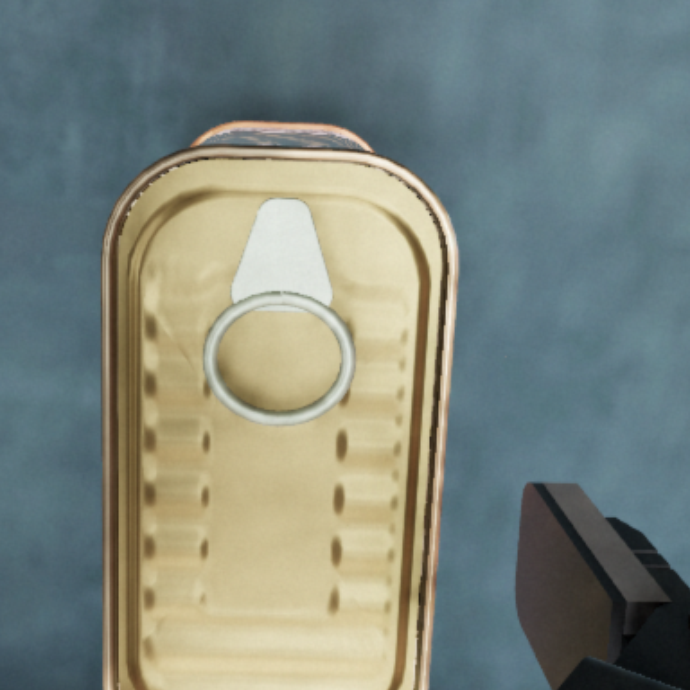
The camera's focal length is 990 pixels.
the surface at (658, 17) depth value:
8.5 in
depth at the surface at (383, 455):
5.6 in
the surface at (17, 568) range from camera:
9.4 in
